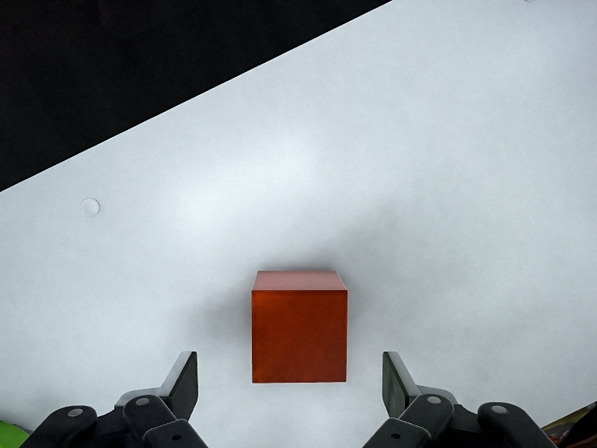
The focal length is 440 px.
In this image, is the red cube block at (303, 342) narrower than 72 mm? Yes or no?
yes
